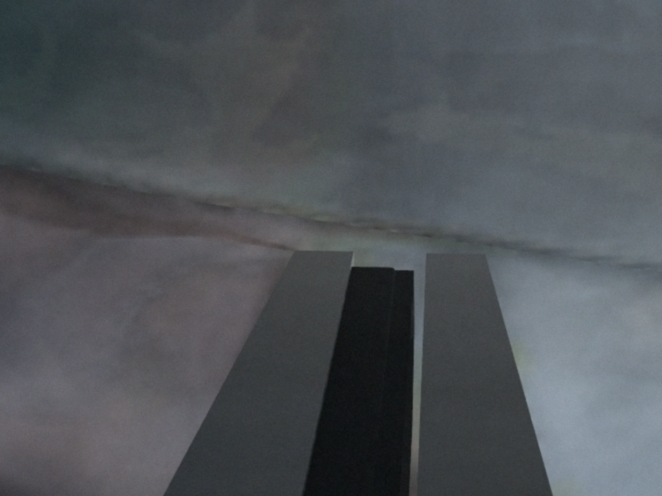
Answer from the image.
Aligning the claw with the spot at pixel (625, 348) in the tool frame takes 2.1 centimeters to the right and 1.0 centimeters down.
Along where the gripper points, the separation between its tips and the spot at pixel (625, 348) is 2.3 centimeters.
